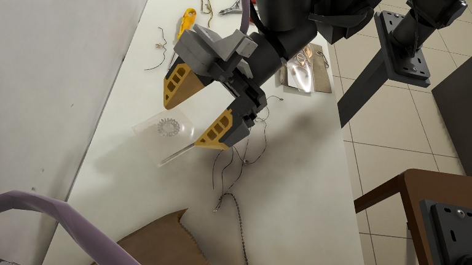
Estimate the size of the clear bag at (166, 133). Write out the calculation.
Physical span ≈ 6.7 cm
Edge pixels: (144, 147), (190, 120)
Span in the image = sqrt((190 - 144)^2 + (147 - 120)^2) = 53 px
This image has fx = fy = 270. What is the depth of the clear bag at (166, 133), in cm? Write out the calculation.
Distance = focal length * physical span / span in the image = 270 * 6.7 / 53 = 34.1 cm
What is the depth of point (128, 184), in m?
0.35
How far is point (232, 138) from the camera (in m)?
0.32
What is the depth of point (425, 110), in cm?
161.4
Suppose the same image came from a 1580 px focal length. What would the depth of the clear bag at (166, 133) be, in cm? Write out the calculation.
Distance = focal length * physical span / span in the image = 1580 * 6.7 / 53 = 199.7 cm
